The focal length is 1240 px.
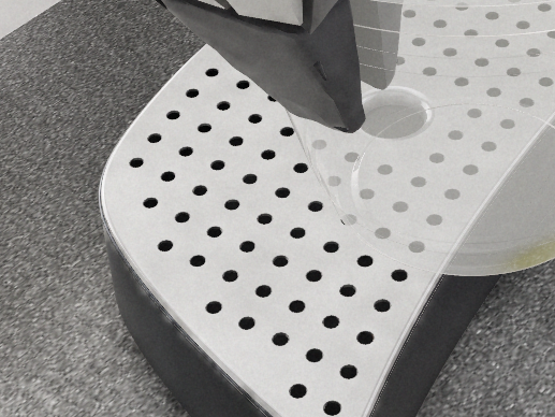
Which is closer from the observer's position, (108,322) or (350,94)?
(350,94)

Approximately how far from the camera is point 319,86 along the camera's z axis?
16.3 cm

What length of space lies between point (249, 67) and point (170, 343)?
0.370 ft

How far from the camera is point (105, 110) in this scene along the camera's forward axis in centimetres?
36.7

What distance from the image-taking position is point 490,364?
0.945 feet

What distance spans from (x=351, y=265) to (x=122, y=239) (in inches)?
2.06

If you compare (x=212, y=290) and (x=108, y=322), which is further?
(x=108, y=322)

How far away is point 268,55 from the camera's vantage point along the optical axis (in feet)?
0.529

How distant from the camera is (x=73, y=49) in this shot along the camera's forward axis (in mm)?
389

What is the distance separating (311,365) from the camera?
0.249m

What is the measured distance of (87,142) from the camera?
0.357 m

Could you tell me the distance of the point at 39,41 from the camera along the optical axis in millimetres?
394

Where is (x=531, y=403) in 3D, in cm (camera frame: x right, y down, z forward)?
(5.7, 4.4, 27.9)

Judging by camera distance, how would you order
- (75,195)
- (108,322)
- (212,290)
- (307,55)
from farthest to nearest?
(75,195) > (108,322) > (212,290) > (307,55)

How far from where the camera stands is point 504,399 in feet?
0.921

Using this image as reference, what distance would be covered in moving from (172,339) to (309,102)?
0.354 feet

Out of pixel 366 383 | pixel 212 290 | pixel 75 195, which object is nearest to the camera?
pixel 366 383

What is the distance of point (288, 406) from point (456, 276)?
0.180 ft

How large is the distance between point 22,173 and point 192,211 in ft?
0.278

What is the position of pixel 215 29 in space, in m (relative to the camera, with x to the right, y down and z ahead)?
(-0.008, -0.023, 0.163)

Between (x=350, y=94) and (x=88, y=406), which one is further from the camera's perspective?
(x=88, y=406)

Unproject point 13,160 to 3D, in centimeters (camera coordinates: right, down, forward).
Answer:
(-7.5, -1.4, 35.4)
